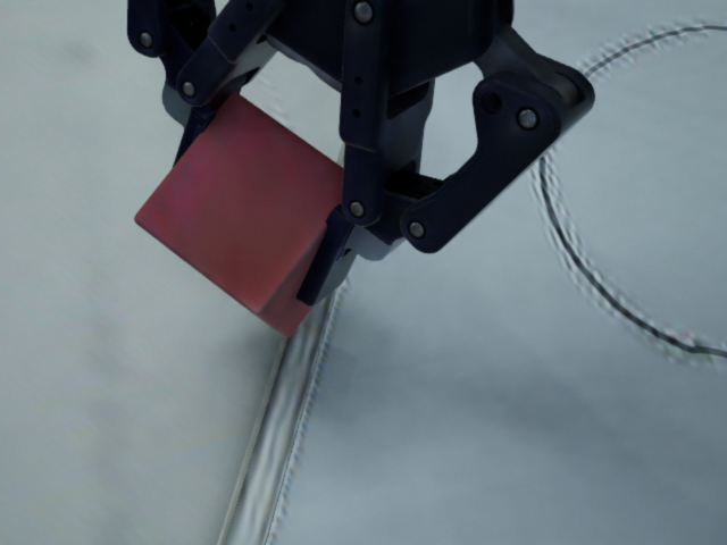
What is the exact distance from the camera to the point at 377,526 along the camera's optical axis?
32.6 centimetres

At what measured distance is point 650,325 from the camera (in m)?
0.387

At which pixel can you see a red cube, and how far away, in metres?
(258, 179), 0.311 metres

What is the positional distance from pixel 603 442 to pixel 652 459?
0.054 ft

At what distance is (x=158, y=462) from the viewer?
0.349 metres

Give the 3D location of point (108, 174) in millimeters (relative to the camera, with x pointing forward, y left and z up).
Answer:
(434, 106, 41)

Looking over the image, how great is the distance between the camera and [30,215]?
16.39 inches

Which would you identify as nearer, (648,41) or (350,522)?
(350,522)

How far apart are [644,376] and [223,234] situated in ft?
0.526

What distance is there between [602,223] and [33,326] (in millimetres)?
222

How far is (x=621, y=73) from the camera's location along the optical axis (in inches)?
18.96

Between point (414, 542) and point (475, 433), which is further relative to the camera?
point (475, 433)

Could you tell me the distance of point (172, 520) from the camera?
33.6cm

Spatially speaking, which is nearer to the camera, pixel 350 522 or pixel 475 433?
pixel 350 522

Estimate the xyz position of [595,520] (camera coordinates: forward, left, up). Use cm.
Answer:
(33.3, -7.3, -7.8)

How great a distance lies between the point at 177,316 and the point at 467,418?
0.114m

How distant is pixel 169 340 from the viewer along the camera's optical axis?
38.2cm

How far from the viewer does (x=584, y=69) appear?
48.1 centimetres
